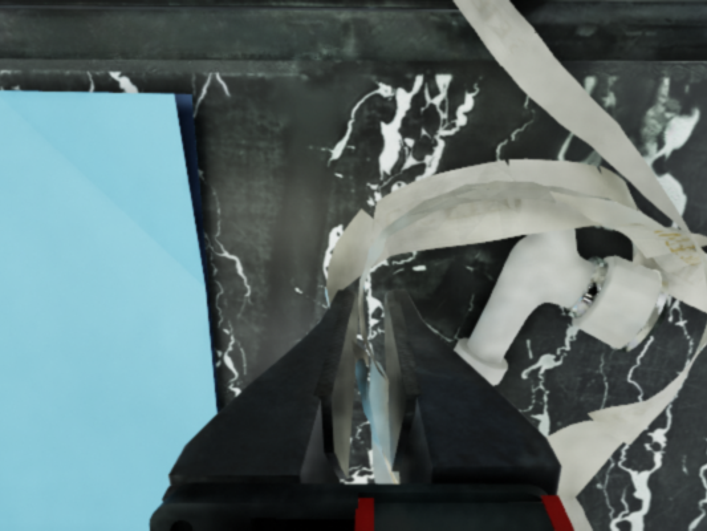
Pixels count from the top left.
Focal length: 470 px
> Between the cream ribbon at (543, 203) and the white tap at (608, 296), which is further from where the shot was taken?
white tap
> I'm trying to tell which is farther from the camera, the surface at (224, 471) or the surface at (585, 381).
surface at (585, 381)
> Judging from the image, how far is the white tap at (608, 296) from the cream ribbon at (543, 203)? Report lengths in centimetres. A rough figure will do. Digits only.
7
